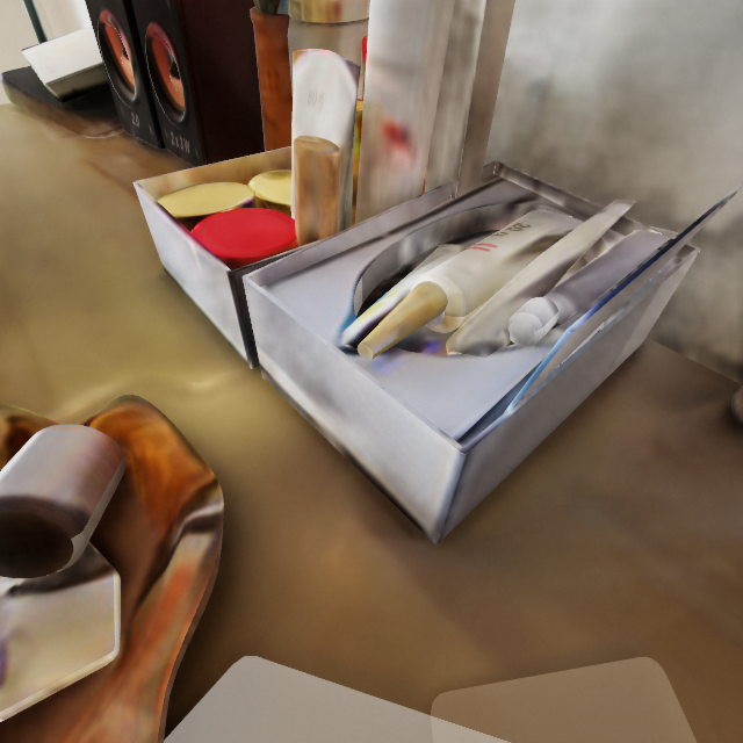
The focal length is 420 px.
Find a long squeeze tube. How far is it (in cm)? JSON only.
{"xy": [446, 282], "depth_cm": 16.9}
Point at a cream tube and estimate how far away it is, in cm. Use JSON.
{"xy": [571, 247], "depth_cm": 19.4}
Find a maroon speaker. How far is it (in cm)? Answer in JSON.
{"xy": [118, 62], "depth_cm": 46.2}
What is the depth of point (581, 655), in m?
0.14
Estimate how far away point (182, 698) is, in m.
0.13
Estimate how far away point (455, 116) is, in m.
0.23
